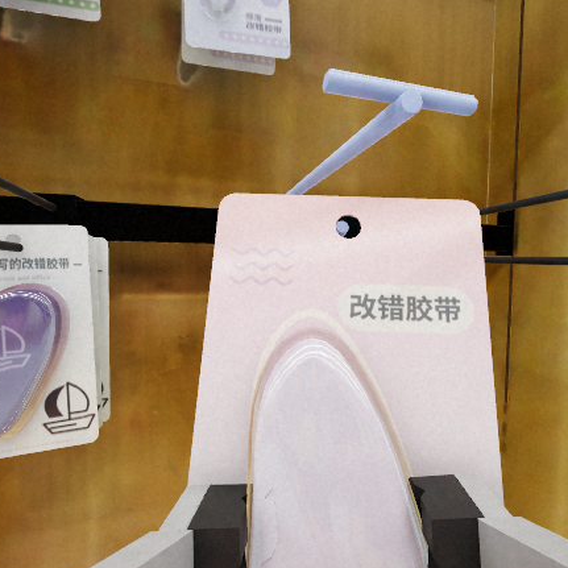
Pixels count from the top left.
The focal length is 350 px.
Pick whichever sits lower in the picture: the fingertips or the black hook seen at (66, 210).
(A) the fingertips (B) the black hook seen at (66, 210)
A
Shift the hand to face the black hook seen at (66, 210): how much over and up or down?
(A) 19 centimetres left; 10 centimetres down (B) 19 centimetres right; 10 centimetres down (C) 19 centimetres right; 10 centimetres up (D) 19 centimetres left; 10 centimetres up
D
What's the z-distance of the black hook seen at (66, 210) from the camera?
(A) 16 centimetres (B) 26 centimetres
B
